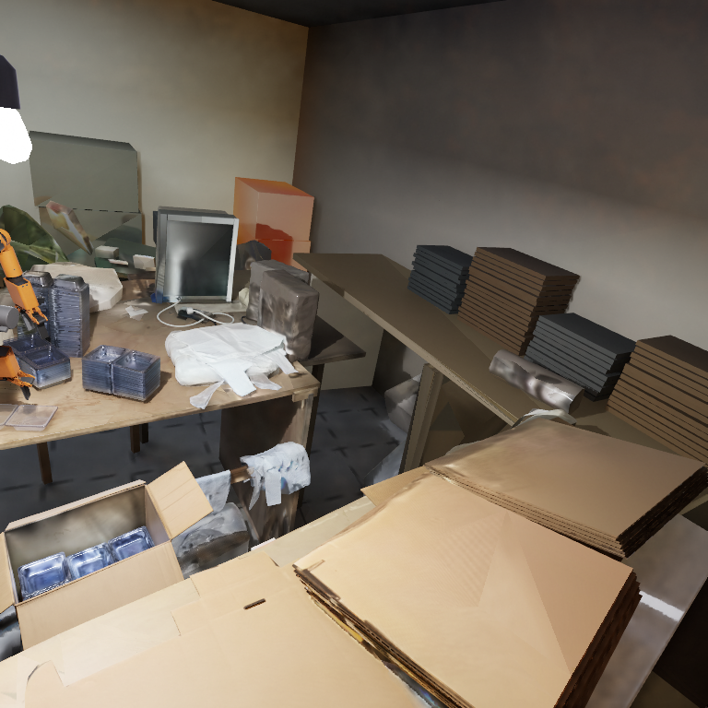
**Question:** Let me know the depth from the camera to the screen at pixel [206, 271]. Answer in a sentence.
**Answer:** The screen at pixel [206, 271] sits about 232.5 centimetres away.

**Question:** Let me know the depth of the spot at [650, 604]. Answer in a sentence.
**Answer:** The spot at [650, 604] sits about 105.2 centimetres away.

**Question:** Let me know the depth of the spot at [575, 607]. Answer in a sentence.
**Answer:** The spot at [575, 607] sits about 77.4 centimetres away.

